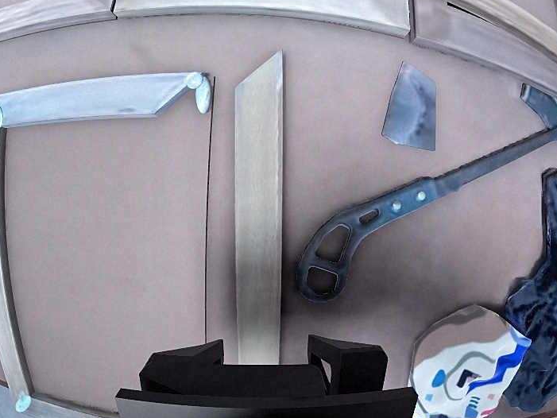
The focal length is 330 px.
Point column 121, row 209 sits 207 millimeters from the camera.
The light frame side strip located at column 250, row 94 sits 198 millimeters from the camera.
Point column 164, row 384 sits 102 millimeters from the camera.
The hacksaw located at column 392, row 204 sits 211 millimeters from the camera.
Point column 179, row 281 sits 213 millimeters from the camera.
